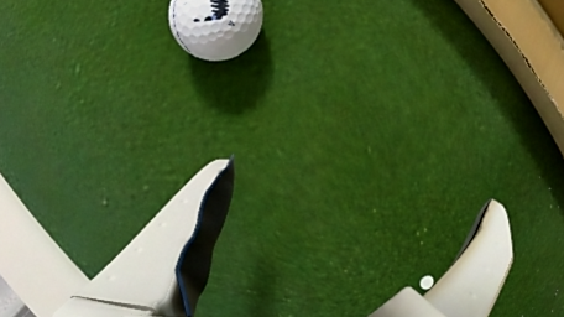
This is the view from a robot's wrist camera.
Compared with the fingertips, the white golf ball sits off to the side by 0.03 meters to the left.
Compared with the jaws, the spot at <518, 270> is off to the right.
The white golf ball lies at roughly 0.13 meters from the camera.
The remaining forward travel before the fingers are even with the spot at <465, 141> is 0.05 meters.
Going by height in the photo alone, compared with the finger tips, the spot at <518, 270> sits lower.
